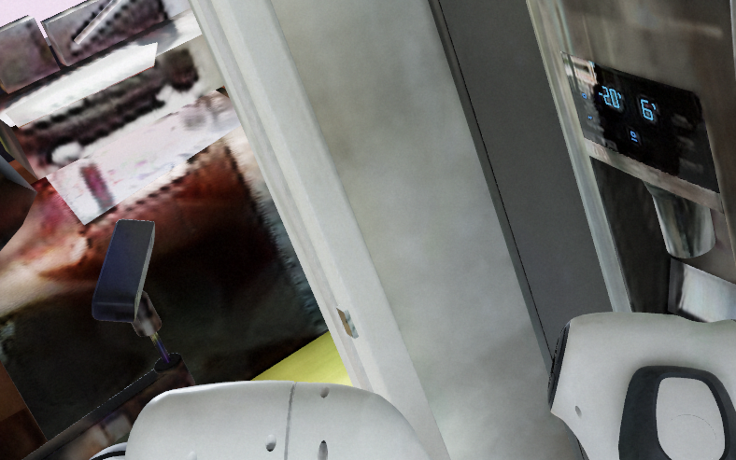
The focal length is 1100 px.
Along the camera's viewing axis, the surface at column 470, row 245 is 74 in out.
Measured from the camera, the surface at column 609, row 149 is 50 in away.
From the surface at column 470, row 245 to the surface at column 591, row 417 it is 44 in.
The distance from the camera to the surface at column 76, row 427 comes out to 47 in.
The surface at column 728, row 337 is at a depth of 31 in.
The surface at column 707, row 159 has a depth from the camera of 43 in.
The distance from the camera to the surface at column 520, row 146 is 66 in.
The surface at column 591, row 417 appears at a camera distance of 30 in.
